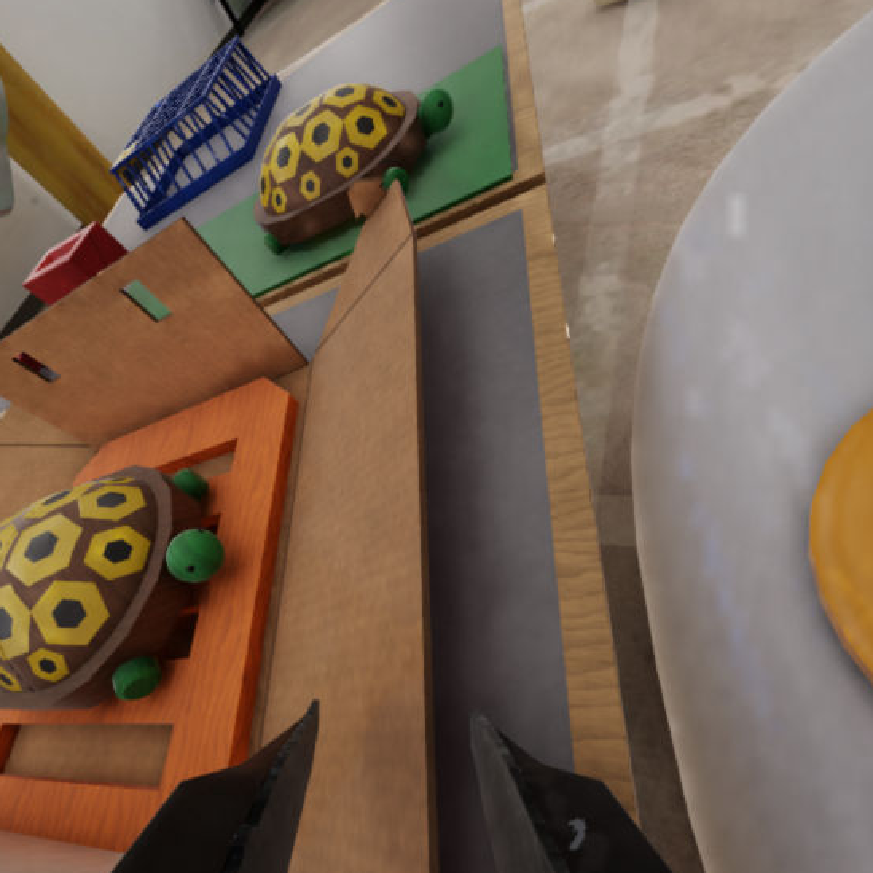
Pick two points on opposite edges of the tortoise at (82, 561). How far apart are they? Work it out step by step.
Real size ≈ 8.4 cm
Endpoints: (65, 490), (114, 694)
Apparent size = sqrt((114 - 65)^2 + (694 - 490)^2) = 210 px
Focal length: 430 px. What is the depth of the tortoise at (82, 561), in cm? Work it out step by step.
Depth = focal length * real size / apparent size = 430 * 8.4 / 210 = 17.2 cm
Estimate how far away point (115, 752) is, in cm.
16.9
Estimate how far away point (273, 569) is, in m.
0.172
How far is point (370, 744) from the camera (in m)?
0.099
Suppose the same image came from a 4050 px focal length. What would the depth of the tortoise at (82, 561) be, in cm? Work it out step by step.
Depth = focal length * real size / apparent size = 4050 * 8.4 / 210 = 162.0 cm
